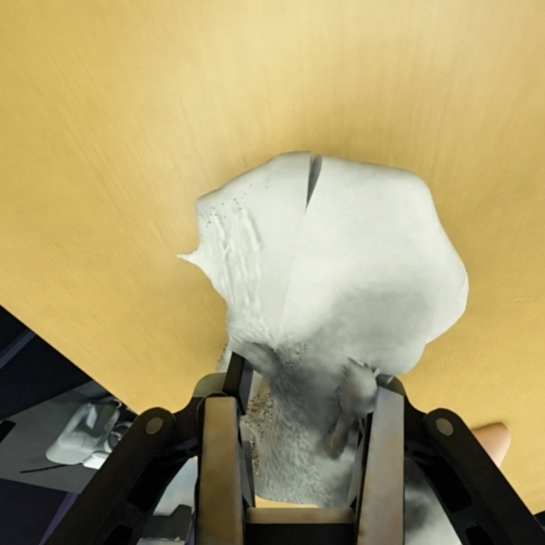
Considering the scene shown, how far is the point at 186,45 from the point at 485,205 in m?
0.187

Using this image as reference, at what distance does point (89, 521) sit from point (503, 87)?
0.752 feet

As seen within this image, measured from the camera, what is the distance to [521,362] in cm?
23.3

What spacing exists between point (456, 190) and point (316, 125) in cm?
9.4

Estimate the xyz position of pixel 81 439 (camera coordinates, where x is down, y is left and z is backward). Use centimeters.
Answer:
(33.1, 36.5, -52.0)

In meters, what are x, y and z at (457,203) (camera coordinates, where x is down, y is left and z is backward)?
(-0.044, -0.120, -0.146)

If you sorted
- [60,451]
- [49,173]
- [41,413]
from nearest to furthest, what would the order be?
[49,173]
[60,451]
[41,413]

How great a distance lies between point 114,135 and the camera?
15.0 cm

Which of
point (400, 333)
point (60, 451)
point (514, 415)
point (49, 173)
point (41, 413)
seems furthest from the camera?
point (41, 413)

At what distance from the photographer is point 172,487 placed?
1.896 feet

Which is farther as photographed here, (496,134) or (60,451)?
(60,451)

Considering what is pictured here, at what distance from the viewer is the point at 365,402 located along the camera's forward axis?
0.080 meters

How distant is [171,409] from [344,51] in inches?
16.73

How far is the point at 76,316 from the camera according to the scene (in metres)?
0.251

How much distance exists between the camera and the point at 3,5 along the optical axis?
0.409 feet

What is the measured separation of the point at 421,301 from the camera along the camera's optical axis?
0.070 m

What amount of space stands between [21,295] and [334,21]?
0.992 feet

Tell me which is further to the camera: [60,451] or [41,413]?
[41,413]

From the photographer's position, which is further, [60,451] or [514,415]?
[60,451]

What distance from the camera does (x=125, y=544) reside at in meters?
0.078

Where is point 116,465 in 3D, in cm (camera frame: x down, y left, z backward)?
(5.9, 4.6, -7.9)

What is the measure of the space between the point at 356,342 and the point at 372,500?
4.2 cm

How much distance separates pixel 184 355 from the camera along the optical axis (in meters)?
0.276
